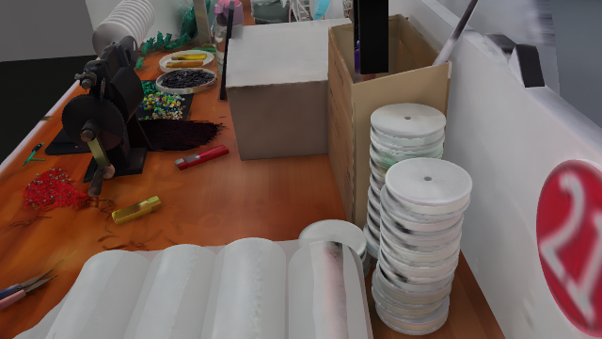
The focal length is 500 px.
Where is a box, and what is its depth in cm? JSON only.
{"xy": [286, 94], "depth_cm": 66.8}
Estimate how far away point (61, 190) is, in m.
0.659
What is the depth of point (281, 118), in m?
0.685
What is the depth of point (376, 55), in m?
0.505
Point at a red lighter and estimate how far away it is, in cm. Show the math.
Location: (185, 161)
Edge pixels: (176, 166), (227, 148)
Apparent span = sqrt((227 - 176)^2 + (166 - 148)^2) = 54 px
True span: about 7.9 cm
Distance = focal length * true span / apparent span = 500 * 7.9 / 54 = 73.1 cm
